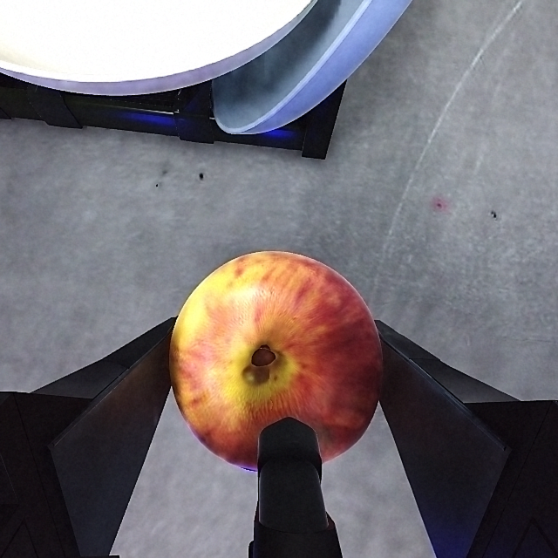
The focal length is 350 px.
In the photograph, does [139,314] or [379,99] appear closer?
[139,314]

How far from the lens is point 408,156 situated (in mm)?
242

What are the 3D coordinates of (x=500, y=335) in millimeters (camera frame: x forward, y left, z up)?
(215, -135, -34)

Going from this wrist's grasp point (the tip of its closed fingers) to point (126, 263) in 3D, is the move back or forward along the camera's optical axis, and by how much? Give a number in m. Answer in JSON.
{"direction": "forward", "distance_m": 0.082}

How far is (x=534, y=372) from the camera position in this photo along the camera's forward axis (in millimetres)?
210

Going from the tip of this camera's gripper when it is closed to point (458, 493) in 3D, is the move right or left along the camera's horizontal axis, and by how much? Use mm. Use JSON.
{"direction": "right", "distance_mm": 42}

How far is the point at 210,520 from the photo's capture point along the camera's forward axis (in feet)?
0.606

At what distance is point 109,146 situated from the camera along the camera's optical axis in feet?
0.768

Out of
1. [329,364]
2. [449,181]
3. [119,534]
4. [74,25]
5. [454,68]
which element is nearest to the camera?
[329,364]

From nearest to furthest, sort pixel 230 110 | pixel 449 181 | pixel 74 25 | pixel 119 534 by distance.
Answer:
pixel 74 25, pixel 119 534, pixel 230 110, pixel 449 181

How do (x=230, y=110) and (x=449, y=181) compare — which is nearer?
(x=230, y=110)

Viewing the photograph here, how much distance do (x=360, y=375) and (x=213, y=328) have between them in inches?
1.66

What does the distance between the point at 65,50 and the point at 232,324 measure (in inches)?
5.72

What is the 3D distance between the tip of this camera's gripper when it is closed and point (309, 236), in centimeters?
10.4

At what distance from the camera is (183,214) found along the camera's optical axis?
0.737 feet

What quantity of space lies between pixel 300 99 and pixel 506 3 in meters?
0.267

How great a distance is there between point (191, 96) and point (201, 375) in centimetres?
17.3

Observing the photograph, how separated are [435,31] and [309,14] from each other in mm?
139

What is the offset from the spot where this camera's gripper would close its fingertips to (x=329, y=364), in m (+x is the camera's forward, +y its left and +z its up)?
(-0.039, -0.015, -0.002)

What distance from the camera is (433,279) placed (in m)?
0.221

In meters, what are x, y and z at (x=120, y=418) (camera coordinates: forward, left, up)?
(0.086, 0.038, -0.034)

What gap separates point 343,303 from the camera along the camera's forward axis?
3.94 inches

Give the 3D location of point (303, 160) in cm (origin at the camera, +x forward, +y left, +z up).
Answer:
(23.7, -1.7, 7.9)

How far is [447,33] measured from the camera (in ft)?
0.881

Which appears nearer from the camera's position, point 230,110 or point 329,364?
point 329,364

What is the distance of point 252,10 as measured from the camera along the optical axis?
16.1 cm

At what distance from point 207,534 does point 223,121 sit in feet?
0.729
